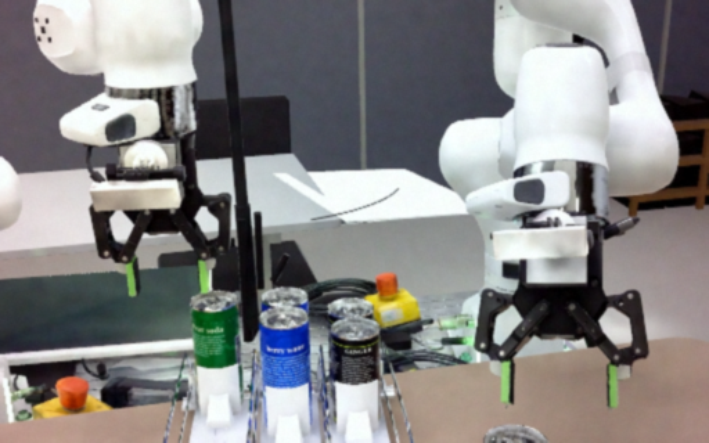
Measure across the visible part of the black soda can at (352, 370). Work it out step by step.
Actual span ≈ 5.1 cm
Opposite edges: (332, 370), (380, 370)
Span in the image = 380 - 332 = 48 px
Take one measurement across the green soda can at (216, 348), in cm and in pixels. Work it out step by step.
Actual span ≈ 5.1 cm
Opposite edges: (194, 350), (240, 347)
Span in the image = √((240 - 194)² + (350 - 347)²) = 46 px
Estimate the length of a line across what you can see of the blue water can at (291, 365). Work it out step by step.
Actual span ≈ 5.0 cm
Opposite edges: (261, 367), (309, 364)
Span in the image = √((309 - 261)² + (367 - 364)²) = 48 px
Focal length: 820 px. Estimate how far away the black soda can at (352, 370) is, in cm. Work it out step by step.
Depth = focal length × actual span / span in the image = 820 × 5.1 / 48 = 87.1 cm
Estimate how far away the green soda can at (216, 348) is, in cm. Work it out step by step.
Depth = focal length × actual span / span in the image = 820 × 5.1 / 46 = 90.9 cm
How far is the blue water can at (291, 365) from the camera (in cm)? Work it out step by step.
Depth = focal length × actual span / span in the image = 820 × 5.0 / 48 = 85.4 cm
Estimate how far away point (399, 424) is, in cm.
92.1
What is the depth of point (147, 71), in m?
0.762
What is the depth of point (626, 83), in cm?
87.7
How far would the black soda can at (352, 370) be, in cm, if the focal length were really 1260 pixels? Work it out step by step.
Depth = focal length × actual span / span in the image = 1260 × 5.1 / 48 = 133.9 cm
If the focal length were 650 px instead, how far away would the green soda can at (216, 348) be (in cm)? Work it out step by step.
Depth = focal length × actual span / span in the image = 650 × 5.1 / 46 = 72.1 cm
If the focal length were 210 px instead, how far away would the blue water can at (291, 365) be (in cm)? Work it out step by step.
Depth = focal length × actual span / span in the image = 210 × 5.0 / 48 = 21.9 cm
